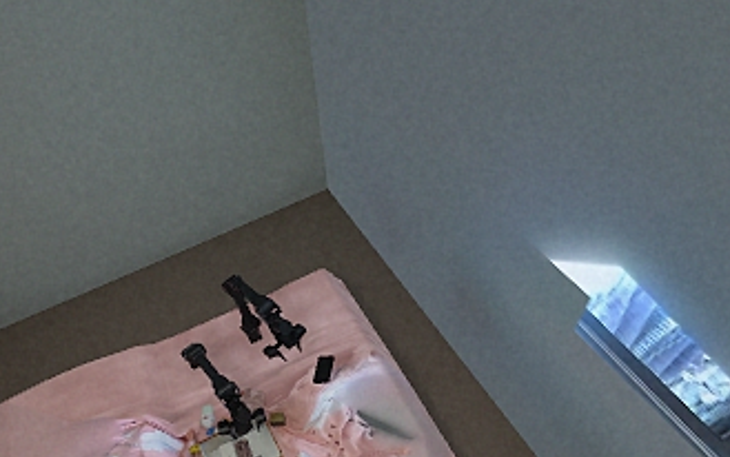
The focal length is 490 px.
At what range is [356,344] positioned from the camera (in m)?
2.124

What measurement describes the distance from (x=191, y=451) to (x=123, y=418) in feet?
1.066

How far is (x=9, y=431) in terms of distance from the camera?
1.799 m

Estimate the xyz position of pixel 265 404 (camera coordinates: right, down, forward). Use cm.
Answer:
(-41.3, 75.1, 197.0)

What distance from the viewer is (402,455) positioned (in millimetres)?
1766

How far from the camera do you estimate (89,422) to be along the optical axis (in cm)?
177.8

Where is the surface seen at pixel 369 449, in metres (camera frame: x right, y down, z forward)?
(0.029, 0.825, 1.765)

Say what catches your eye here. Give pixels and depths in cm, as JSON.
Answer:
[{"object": "pink duvet", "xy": [347, 338], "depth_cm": 215.4}]

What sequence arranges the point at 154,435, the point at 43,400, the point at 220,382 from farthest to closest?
the point at 43,400 > the point at 154,435 > the point at 220,382

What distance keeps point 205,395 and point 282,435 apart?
41.2 centimetres

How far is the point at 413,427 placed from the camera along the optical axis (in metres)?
1.879

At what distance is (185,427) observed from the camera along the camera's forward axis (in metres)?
1.899

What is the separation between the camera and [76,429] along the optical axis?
1.756 m

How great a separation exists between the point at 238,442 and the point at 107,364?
75.8 cm

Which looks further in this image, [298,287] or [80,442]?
[298,287]

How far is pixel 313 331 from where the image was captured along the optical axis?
7.173 ft

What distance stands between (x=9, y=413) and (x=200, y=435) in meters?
0.925

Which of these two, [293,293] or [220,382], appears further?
[293,293]
